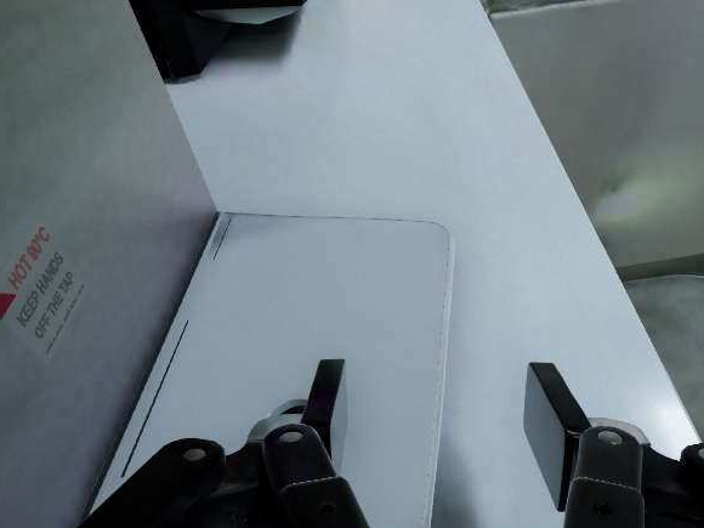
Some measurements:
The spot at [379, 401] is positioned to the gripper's left.
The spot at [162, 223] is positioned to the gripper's left.
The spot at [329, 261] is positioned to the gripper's left.
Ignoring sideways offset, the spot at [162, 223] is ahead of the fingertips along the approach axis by 5 centimeters.
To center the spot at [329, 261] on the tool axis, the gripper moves 4 centimeters to the left and 2 centimeters up.
